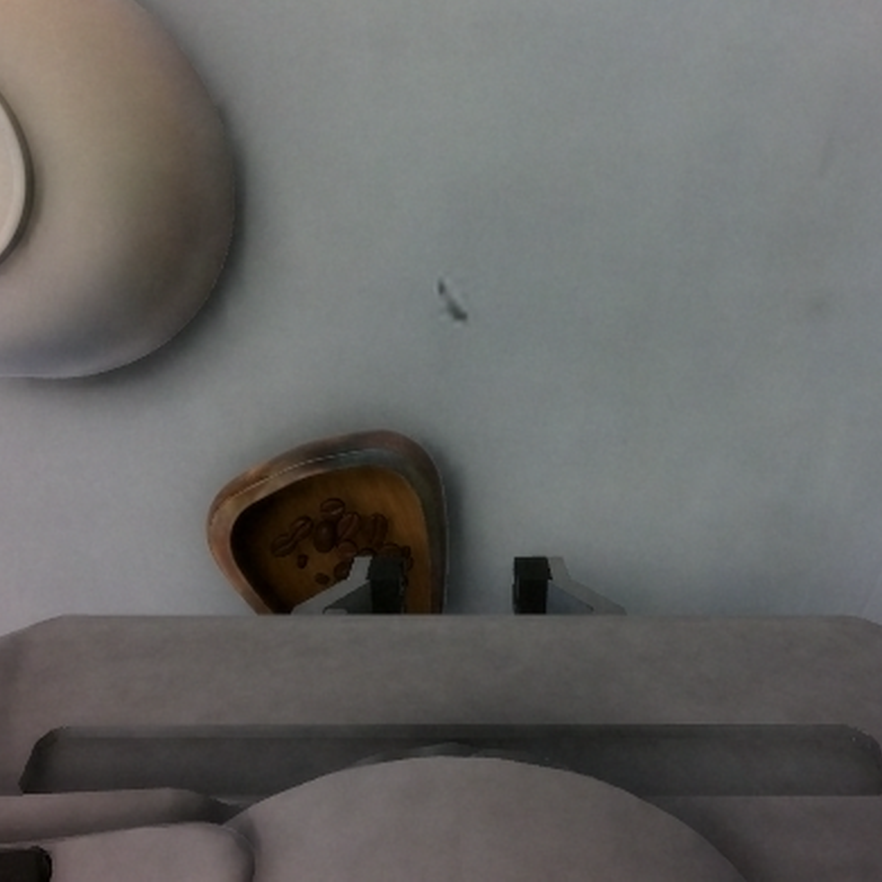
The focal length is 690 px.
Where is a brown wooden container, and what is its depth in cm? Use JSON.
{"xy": [393, 490], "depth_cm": 23.8}
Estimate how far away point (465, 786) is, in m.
0.076
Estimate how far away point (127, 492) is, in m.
0.234
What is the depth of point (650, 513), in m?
0.257
